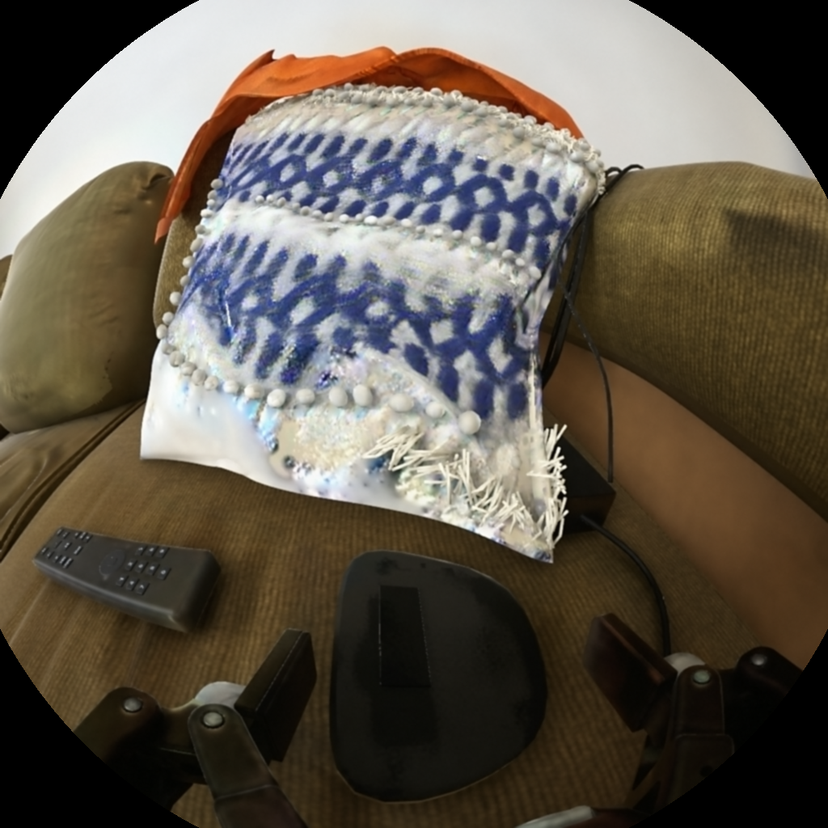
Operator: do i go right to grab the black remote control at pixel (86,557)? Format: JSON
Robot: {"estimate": false}
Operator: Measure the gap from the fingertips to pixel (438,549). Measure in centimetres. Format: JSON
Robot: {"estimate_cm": 7.9}
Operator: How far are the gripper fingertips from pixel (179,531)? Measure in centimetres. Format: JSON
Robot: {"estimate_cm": 18.8}
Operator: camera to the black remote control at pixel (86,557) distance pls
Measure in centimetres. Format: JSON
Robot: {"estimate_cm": 10.8}
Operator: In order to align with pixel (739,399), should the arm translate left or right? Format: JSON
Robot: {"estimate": "right"}
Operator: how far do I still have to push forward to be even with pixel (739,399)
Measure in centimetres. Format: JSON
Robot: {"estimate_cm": 2.1}
